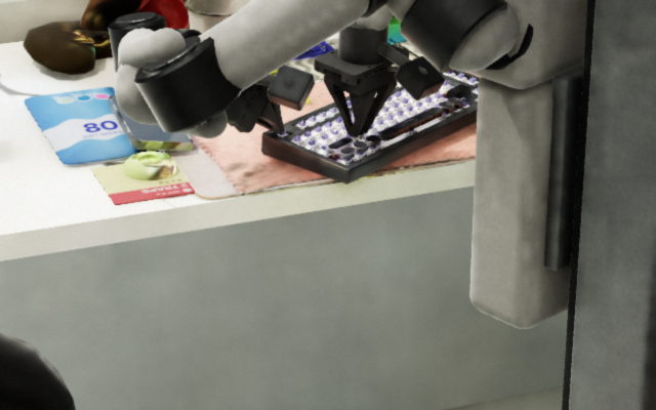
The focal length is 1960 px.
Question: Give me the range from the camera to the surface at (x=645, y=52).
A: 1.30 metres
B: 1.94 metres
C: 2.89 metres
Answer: B

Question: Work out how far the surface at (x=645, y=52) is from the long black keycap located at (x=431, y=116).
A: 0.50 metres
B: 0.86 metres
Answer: A

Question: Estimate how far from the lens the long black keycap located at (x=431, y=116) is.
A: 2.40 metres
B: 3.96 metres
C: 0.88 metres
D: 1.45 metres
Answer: A

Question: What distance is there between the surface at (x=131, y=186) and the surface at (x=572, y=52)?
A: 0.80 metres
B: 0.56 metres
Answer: B

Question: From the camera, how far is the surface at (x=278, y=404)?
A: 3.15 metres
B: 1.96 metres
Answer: A

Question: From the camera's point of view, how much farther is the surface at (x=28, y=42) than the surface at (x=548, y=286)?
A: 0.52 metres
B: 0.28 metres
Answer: A

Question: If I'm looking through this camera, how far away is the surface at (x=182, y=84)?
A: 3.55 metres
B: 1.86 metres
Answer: B

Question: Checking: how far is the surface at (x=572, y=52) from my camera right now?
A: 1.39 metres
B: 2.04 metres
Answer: B

